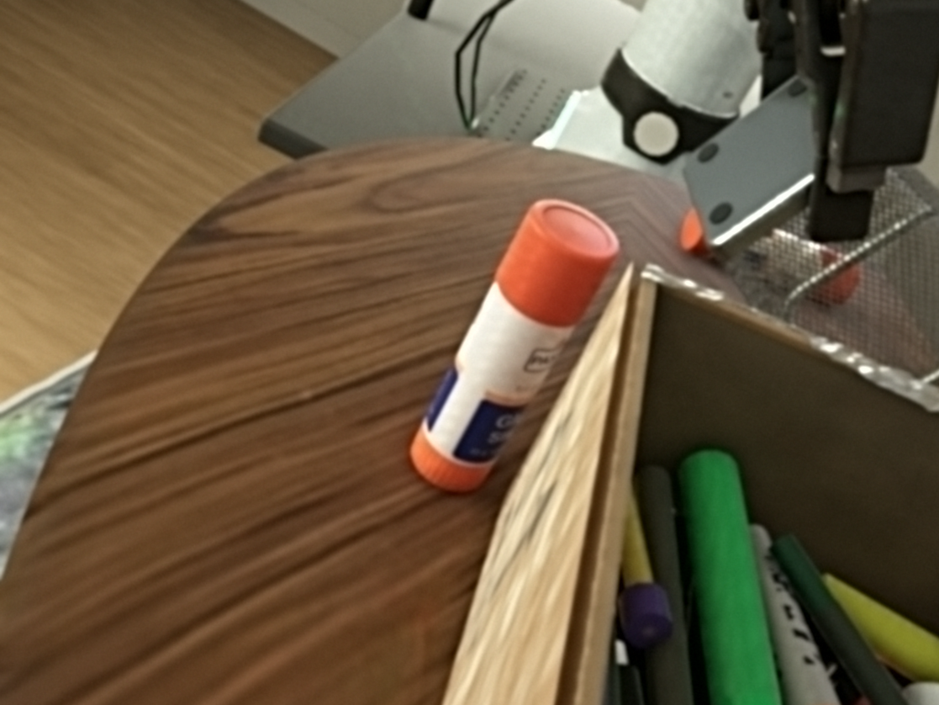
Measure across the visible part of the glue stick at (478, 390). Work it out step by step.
Physical span ≈ 2.6 cm
Endpoints: (448, 373), (522, 415)
Apparent span = √((522 - 448)² + (415 - 373)²) = 85 px
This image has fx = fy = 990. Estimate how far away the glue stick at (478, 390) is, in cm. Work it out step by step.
Depth = focal length · physical span / apparent span = 990 · 2.6 / 85 = 30.3 cm
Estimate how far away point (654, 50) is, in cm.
78.2
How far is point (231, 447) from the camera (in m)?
0.291
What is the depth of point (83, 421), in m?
0.275
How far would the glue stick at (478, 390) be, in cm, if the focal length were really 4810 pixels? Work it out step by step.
Depth = focal length · physical span / apparent span = 4810 · 2.6 / 85 = 147.1 cm
